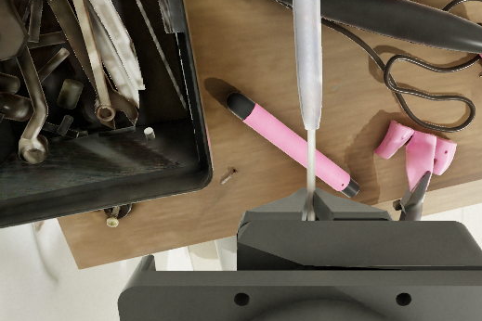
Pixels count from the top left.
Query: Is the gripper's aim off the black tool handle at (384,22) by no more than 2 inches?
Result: no
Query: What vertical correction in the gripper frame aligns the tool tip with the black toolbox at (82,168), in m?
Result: down: 0.020 metres
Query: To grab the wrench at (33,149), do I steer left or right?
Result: left
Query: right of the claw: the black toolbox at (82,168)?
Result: no
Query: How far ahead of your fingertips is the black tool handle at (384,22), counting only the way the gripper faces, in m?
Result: 0.145 metres
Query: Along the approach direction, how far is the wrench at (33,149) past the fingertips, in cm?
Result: 8.0 centimetres
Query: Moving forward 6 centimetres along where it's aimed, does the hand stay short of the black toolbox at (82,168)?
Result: yes
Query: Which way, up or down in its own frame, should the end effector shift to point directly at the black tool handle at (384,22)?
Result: up
